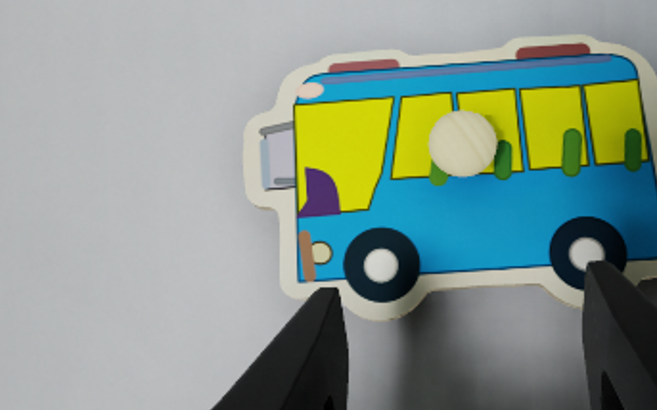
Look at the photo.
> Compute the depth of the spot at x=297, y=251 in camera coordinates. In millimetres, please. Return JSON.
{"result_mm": 153}
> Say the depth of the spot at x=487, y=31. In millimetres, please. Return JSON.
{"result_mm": 162}
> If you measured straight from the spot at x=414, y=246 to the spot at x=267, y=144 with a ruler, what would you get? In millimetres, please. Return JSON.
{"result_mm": 35}
